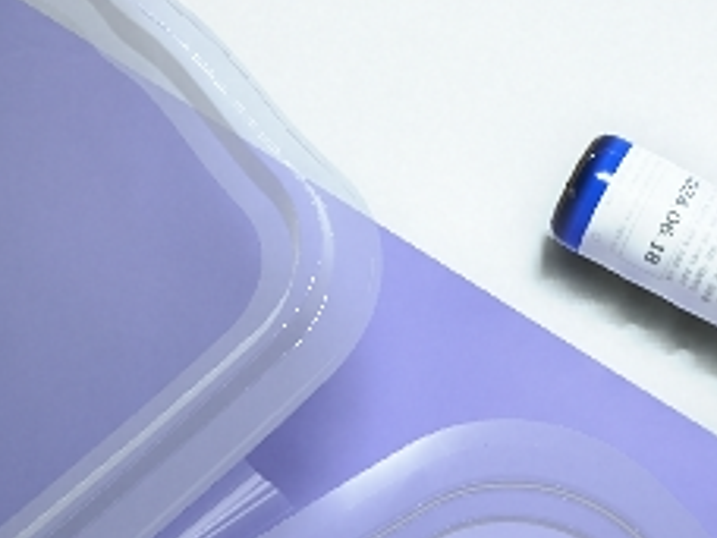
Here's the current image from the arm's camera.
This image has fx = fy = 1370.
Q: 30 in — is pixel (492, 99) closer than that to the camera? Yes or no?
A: Yes
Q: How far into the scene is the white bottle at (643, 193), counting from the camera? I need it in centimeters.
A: That's 25 cm.
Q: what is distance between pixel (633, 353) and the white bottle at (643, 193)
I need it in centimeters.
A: About 3 cm.
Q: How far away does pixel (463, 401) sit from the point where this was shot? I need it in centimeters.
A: Roughly 26 cm.
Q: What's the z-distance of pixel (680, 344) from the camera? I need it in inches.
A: Around 10 in.
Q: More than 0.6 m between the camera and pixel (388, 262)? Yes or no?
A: No
